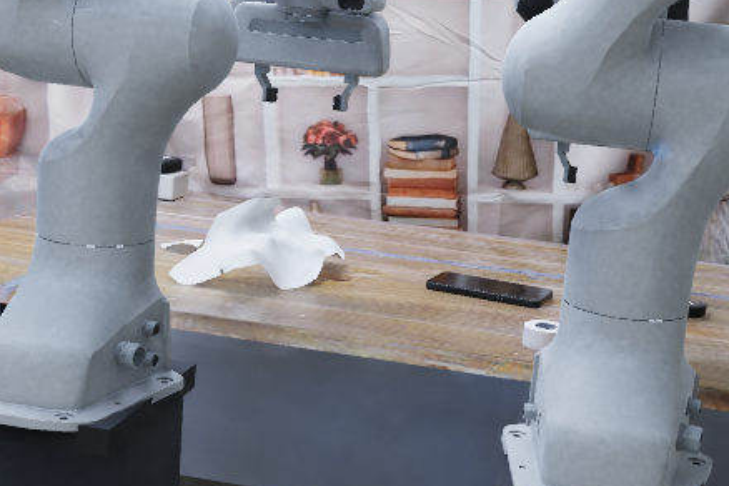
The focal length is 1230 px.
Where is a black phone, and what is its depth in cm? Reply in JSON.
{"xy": [490, 285], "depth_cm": 173.0}
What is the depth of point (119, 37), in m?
1.062
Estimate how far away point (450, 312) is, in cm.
161.3
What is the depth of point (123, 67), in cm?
106.6
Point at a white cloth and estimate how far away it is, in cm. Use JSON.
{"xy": [297, 265], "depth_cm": 170.4}
